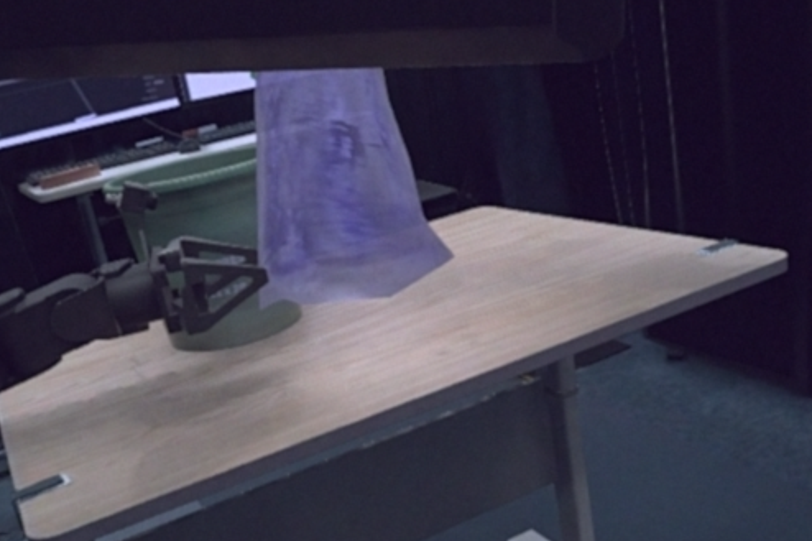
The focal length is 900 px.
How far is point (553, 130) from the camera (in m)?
2.496
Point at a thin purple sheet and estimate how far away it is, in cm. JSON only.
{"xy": [314, 168], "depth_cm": 84.7}
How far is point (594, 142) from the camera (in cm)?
254.9
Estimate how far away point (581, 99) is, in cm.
251.8
